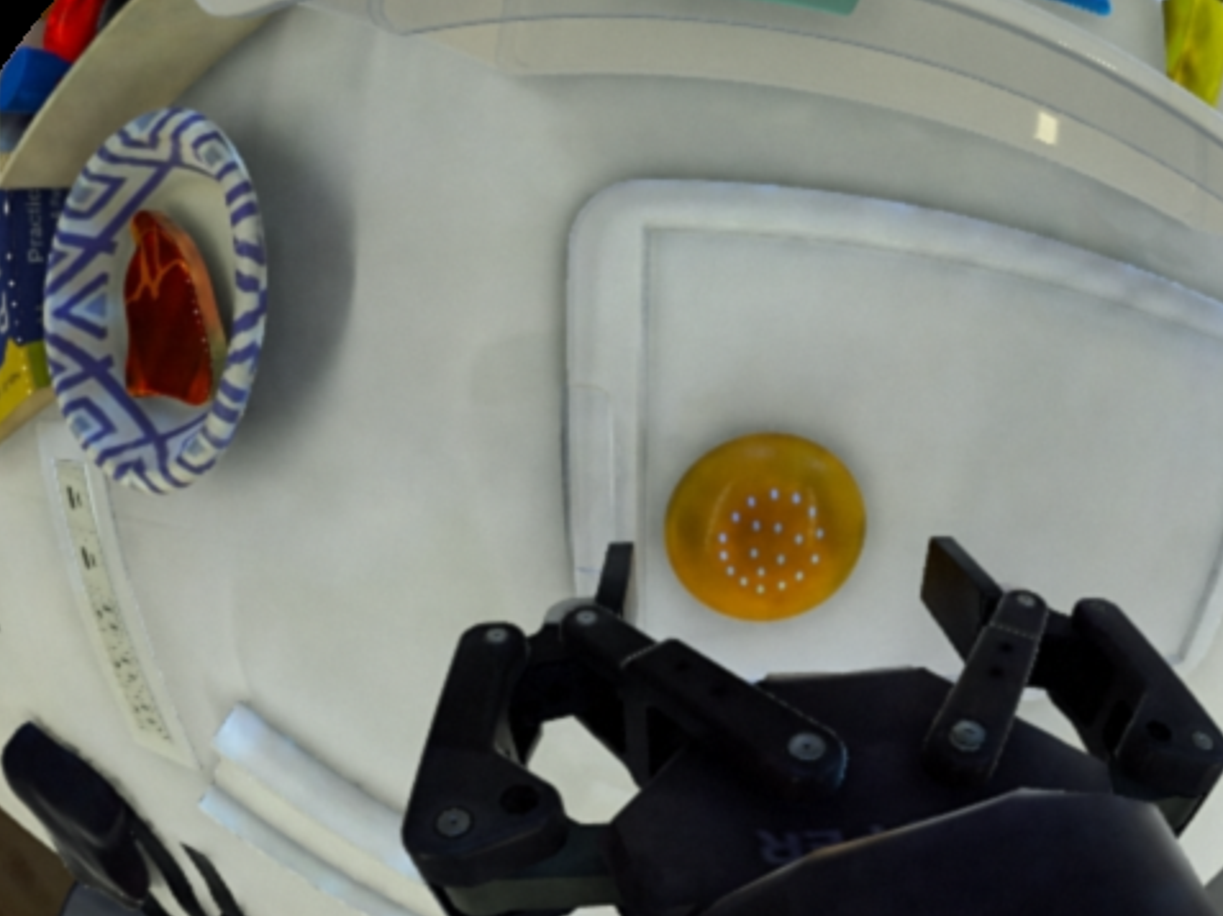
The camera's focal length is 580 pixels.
**Question:** To pick up the orange toy near (770, 547), how wide is it across? (Unit: mm) Answer in a sentence.
**Answer:** The orange toy near (770, 547) has a width of 68 mm.

**Question:** Please tell me the depth of the black bag near (111, 817) as seen from the camera. (Unit: mm) Answer in a sentence.
**Answer:** The black bag near (111, 817) sits 275 mm from the camera.

**Question:** I want to know how far the orange toy near (770, 547) is from the black bag near (111, 817). (Unit: mm) Answer in a sentence.
**Answer:** Measured in 3D, the distance from the orange toy near (770, 547) to the black bag near (111, 817) is 583 mm.

